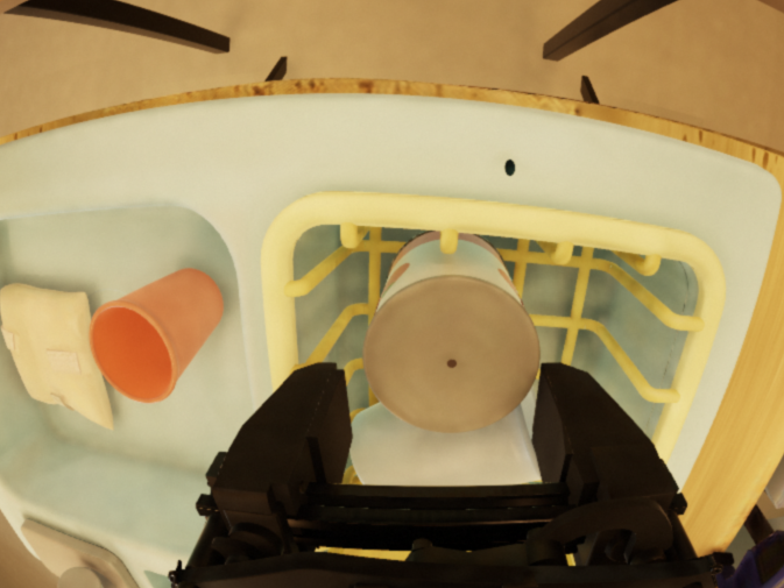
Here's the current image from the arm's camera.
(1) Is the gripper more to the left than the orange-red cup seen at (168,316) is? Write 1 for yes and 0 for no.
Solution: 0
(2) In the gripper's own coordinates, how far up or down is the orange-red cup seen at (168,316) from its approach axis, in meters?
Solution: up by 0.015m
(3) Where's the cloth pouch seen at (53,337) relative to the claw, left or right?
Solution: left
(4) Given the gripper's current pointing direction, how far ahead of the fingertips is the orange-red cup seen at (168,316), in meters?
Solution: roughly 0.024m
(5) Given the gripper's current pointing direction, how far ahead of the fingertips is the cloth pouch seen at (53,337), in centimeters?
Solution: roughly 5.1cm
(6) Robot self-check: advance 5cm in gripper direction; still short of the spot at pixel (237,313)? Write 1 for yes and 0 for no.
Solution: 1
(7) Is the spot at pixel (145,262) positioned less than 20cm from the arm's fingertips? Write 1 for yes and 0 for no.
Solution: 1
